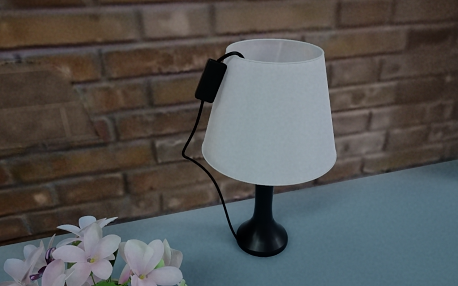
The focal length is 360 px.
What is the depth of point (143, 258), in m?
0.395
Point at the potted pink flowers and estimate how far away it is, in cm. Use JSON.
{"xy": [139, 260], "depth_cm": 39.4}
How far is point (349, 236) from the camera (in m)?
0.693
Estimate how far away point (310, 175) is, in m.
0.514
